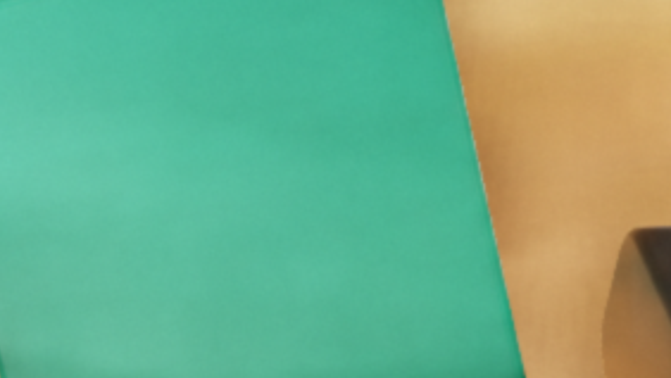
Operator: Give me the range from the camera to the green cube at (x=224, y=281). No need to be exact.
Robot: 9 centimetres
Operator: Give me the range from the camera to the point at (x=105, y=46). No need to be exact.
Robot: 9 centimetres
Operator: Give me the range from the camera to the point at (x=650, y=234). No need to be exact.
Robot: 10 centimetres
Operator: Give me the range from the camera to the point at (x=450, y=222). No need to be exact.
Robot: 9 centimetres
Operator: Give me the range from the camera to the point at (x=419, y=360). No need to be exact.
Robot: 9 centimetres
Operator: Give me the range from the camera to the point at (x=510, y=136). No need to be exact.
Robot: 12 centimetres
